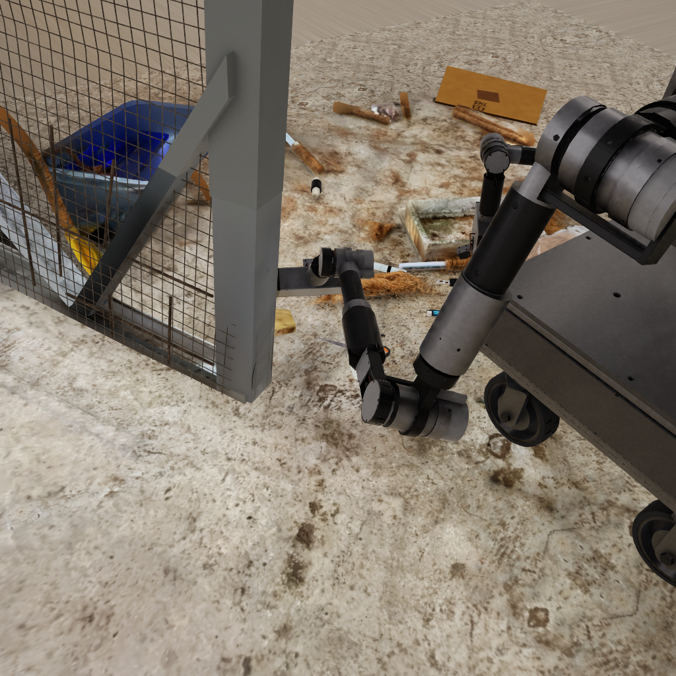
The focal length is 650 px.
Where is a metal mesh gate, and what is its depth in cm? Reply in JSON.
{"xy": [251, 88], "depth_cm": 78.7}
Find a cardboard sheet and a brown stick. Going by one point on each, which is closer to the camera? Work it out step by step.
Cardboard sheet: pixel (461, 88), depth ≈ 253.6 cm
Brown stick: pixel (378, 119), depth ≈ 225.2 cm
Compare the depths: 225.2 < 253.6
Answer: brown stick
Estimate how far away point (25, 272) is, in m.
1.365
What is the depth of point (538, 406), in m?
1.173
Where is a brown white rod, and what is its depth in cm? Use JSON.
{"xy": [298, 148], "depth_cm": 204.5}
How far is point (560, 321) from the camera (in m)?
0.994
